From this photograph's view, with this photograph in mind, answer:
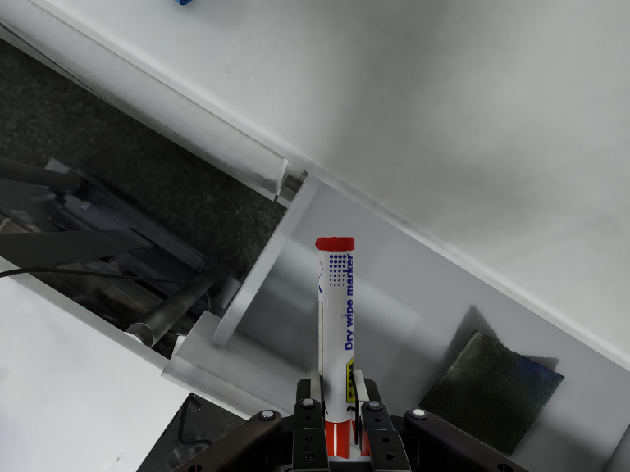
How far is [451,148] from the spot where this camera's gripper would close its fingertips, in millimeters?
167

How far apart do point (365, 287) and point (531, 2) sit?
303mm

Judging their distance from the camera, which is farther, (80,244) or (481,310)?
(80,244)

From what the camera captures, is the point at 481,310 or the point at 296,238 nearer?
the point at 296,238

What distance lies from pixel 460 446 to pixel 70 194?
3.653ft

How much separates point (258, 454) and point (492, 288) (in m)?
0.394

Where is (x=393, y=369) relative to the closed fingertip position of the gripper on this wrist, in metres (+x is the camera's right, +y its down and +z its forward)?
(0.084, 0.079, 0.241)

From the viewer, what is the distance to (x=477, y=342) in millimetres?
432

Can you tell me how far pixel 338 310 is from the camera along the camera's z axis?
0.188 metres

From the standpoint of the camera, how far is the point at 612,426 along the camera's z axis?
48.8cm

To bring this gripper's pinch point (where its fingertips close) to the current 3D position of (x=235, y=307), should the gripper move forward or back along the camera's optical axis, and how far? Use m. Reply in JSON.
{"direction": "forward", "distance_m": 0.148}

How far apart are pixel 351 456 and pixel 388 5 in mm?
347

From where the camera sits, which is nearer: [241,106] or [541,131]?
[241,106]

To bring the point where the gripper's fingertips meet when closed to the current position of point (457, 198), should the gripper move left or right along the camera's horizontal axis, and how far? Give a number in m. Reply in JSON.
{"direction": "right", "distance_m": 0.084}

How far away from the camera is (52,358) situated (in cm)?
35.5

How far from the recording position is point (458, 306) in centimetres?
45.3

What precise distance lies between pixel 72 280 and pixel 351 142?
89.6 cm

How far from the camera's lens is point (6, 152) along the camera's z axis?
3.358 ft

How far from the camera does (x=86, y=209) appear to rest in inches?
39.33

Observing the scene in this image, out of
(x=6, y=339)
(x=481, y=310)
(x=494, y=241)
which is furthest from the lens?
(x=481, y=310)

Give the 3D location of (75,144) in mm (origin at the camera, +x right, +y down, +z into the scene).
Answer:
(-682, -261, 1045)

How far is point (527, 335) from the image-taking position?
18.38 inches

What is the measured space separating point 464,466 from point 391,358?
32.6 centimetres

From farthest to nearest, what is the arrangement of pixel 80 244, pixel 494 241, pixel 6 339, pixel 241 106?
pixel 80 244 > pixel 6 339 > pixel 494 241 > pixel 241 106

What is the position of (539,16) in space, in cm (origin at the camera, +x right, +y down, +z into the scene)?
(15.1, -14.7, 24.6)

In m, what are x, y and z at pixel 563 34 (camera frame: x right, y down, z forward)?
(0.169, -0.137, 0.249)

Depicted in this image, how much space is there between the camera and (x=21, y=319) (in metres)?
0.351
